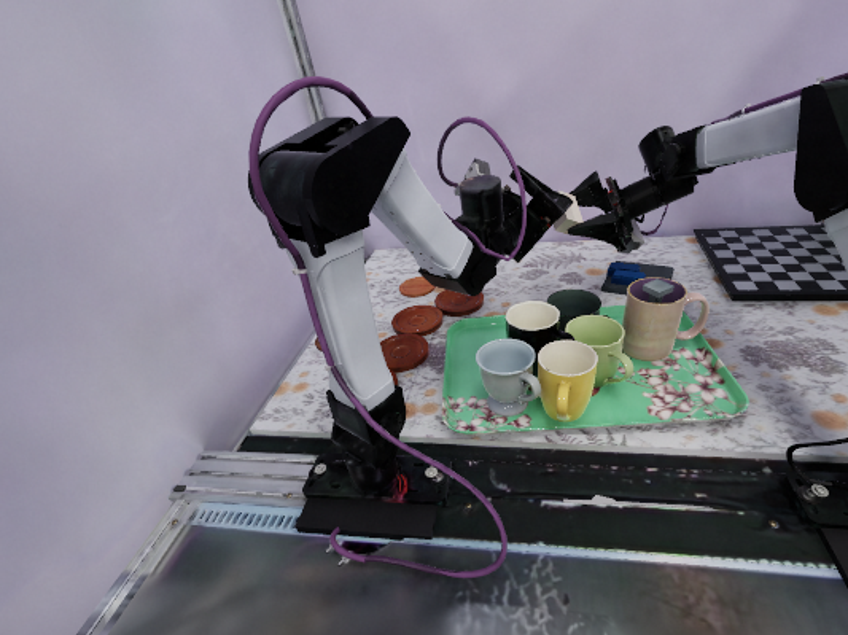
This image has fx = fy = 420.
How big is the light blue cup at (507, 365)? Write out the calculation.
Real size ≈ 11.9 cm
Edge pixels: (501, 339), (520, 413)
Size in the image = sqrt((520 - 501)^2 + (413 - 339)^2) = 76 px
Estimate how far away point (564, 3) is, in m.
0.837
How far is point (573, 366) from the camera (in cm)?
64.1
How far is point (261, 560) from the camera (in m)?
0.519
